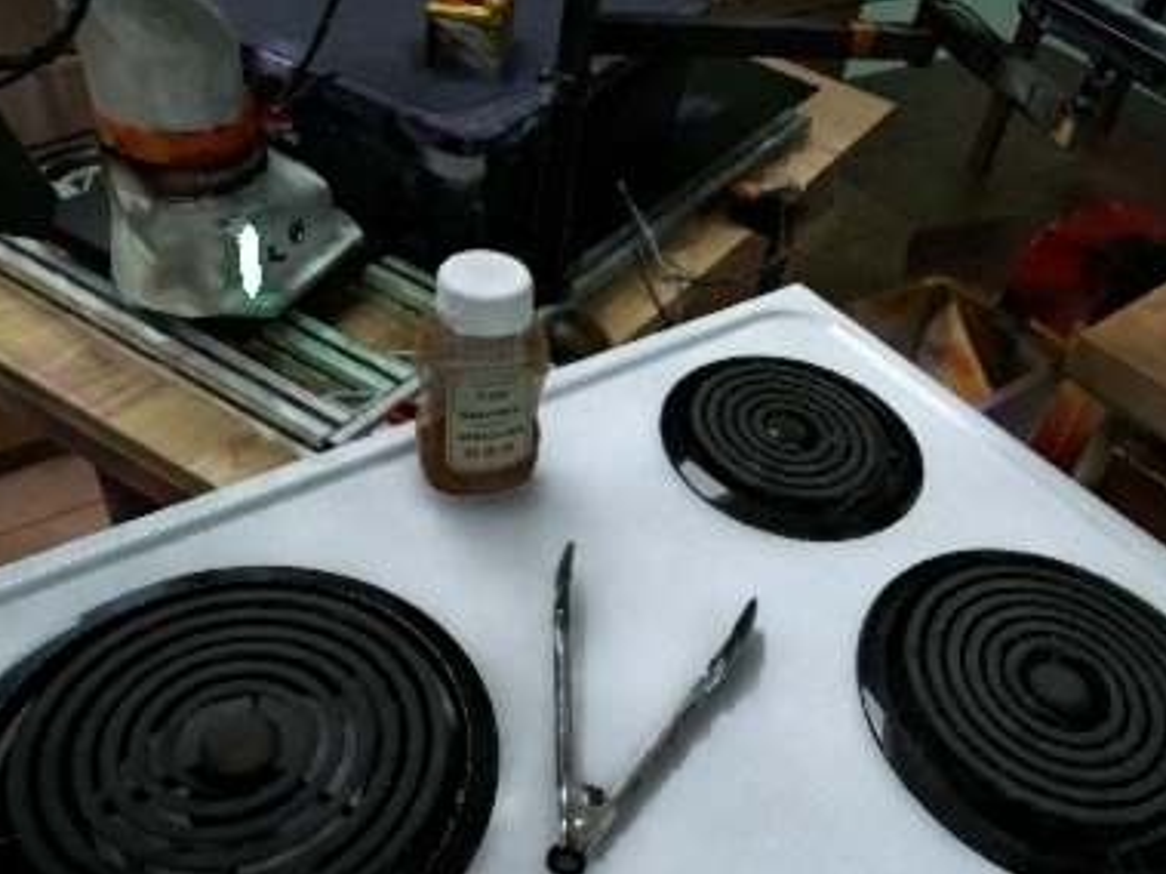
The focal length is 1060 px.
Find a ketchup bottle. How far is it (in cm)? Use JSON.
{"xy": [463, 441], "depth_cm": 63.1}
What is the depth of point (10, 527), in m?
1.641
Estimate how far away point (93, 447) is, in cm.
92.1
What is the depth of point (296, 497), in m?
0.631
